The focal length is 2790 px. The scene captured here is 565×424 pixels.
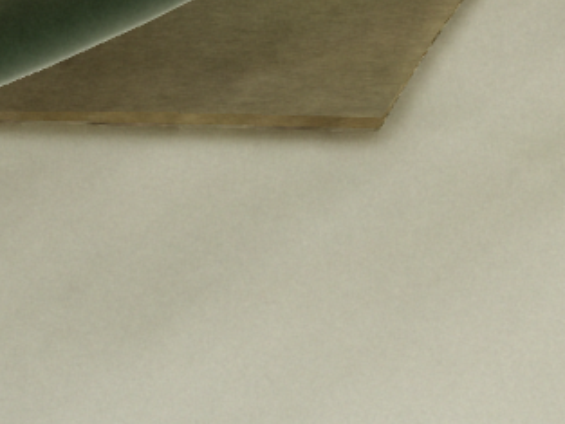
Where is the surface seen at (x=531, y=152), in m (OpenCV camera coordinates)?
(0.029, -0.007, 0.326)

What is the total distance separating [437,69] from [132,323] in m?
0.089

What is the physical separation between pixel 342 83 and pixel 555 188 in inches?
1.67

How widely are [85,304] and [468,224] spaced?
45mm

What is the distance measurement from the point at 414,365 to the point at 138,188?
6.2 cm

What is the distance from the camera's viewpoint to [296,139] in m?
0.334

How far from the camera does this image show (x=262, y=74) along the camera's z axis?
35.2 cm

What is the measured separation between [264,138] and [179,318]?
5.7 cm

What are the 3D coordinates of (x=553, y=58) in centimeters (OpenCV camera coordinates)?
(3.5, -2.0, 36.0)

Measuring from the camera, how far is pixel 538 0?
385mm

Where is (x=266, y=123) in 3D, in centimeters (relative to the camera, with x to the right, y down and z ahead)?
(-0.2, -1.1, 33.5)

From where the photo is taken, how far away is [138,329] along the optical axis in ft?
0.921

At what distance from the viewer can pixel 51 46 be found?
0.264m

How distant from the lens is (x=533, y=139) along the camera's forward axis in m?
0.330

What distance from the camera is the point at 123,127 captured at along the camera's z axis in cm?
34.2

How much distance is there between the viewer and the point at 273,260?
297 millimetres

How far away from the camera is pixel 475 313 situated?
0.280 meters
